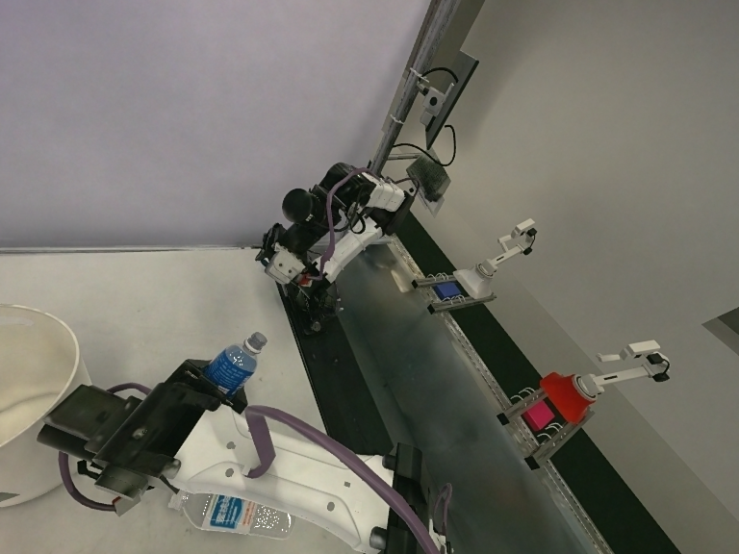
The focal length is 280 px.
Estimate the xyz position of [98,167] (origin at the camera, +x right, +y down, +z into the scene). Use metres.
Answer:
(-0.595, -0.240, 0.615)

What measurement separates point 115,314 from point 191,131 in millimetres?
441

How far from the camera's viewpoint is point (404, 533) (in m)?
0.216

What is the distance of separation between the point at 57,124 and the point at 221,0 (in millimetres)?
391

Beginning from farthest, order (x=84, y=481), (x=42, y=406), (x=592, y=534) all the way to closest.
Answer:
1. (x=592, y=534)
2. (x=42, y=406)
3. (x=84, y=481)

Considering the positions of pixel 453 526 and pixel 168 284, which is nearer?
pixel 453 526

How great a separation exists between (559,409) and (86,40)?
1.466m

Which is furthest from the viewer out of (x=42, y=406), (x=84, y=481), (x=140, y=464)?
(x=42, y=406)

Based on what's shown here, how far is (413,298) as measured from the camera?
41.27 inches

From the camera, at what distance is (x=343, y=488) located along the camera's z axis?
231mm

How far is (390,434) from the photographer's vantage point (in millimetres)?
681

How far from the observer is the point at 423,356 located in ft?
2.904

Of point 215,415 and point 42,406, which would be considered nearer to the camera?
point 215,415

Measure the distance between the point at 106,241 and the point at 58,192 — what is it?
0.158 m

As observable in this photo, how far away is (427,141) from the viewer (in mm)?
752

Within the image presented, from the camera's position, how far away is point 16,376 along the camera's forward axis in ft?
1.410

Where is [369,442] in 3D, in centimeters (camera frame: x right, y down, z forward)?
(0.1, 38.5, 64.9)

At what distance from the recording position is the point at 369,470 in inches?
6.51

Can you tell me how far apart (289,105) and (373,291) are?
0.600 m

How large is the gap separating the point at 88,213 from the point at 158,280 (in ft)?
0.725

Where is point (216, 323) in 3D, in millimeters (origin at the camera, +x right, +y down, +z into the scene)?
(-376, 115, 691)

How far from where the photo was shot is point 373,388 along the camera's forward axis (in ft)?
2.442

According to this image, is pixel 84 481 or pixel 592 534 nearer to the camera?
pixel 84 481
